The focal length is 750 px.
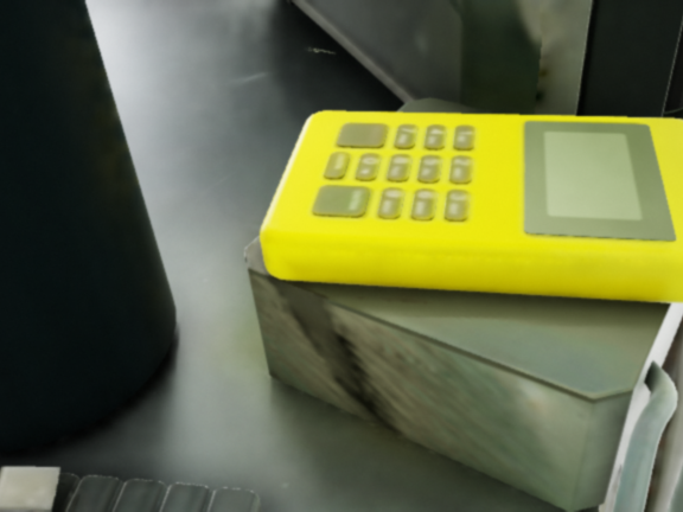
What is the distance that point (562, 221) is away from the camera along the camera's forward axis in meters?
0.170

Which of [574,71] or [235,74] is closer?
[574,71]

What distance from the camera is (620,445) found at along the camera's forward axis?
163 mm

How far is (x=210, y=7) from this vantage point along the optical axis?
444mm

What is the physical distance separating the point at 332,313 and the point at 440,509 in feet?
0.175

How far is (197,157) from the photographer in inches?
12.31

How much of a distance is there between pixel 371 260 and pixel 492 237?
2.8 cm

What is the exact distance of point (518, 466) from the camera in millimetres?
175

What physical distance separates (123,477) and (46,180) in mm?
80

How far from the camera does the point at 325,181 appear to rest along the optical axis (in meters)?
0.190

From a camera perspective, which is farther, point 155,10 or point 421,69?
point 155,10

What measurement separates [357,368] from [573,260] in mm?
59

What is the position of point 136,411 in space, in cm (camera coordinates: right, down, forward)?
(-5.7, 4.3, 20.9)

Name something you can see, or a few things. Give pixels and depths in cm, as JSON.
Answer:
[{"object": "yellow handheld keypad", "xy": [391, 208], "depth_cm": 17.8}]

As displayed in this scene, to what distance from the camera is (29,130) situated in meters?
0.155

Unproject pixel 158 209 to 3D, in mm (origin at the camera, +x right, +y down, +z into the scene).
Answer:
(-70, -18, 285)

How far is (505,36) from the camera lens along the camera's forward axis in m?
0.223
